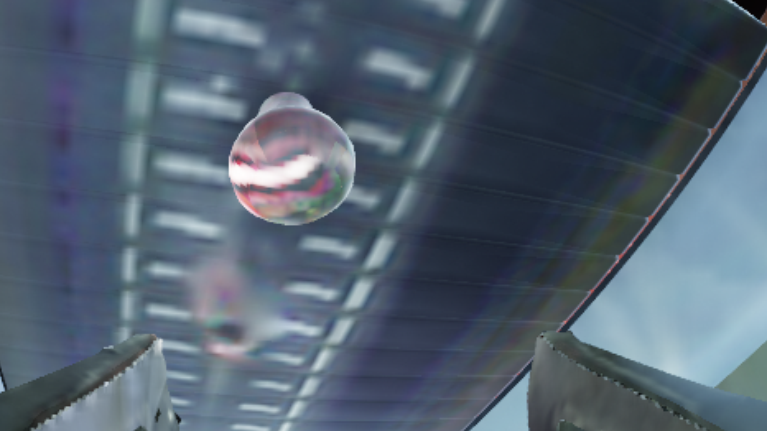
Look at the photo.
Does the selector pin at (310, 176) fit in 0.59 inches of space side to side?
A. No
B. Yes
A
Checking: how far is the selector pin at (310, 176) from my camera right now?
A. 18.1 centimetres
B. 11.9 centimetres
B
